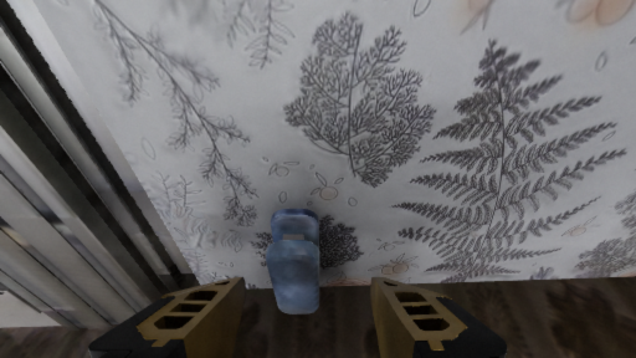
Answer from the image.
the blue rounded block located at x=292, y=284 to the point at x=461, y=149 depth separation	0.020 m
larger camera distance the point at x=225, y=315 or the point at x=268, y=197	the point at x=268, y=197
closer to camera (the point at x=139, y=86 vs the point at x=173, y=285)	the point at x=139, y=86
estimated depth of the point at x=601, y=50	0.104 m
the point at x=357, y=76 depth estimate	0.110 m
